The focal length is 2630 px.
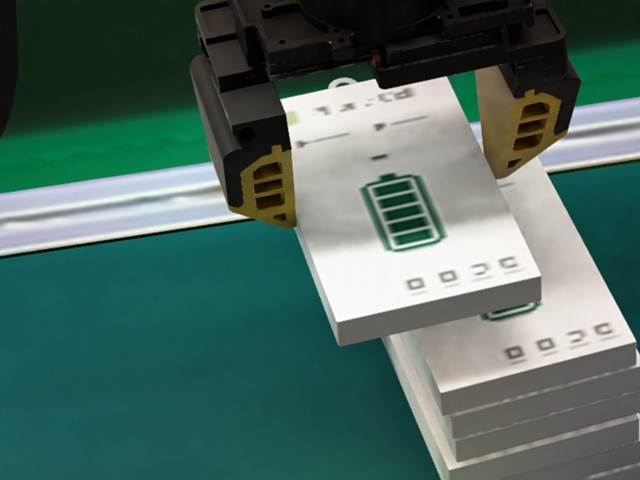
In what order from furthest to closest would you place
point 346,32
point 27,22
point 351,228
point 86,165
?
point 27,22 > point 86,165 > point 351,228 > point 346,32

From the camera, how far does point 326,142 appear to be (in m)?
1.030

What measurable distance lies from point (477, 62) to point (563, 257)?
122 mm

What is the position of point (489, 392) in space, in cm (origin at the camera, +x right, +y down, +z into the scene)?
(6.4, 5.8, 99.1)

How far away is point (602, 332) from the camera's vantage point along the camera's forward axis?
3.282 ft

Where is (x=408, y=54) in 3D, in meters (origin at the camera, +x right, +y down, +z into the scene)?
(0.031, -0.066, 0.932)

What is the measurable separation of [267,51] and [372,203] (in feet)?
0.327

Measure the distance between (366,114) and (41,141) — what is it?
0.882 feet

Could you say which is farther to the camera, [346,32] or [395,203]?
[395,203]

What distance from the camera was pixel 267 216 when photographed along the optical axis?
38.93 inches

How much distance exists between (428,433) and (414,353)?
0.106 feet

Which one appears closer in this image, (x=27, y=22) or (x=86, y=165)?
(x=86, y=165)

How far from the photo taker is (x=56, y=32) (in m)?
1.325

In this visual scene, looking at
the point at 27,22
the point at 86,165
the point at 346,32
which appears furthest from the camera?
the point at 27,22

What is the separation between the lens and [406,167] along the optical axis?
1.015m

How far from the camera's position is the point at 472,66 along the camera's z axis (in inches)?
37.04

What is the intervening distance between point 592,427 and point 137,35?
15.60 inches

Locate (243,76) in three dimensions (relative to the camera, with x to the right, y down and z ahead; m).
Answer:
(-0.028, -0.059, 0.950)

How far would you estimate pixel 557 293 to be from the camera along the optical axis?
101.8 cm

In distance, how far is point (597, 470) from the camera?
103.6 cm

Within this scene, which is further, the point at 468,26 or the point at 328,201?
the point at 328,201

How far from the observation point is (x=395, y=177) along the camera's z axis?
101.2cm

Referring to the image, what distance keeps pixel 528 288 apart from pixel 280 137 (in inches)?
4.27
